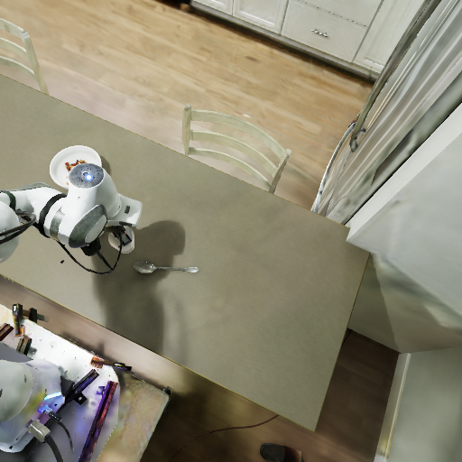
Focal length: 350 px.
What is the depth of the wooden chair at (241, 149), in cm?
137.8
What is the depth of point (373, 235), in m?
1.087
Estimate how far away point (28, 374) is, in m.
0.662
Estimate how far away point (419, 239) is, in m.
1.006
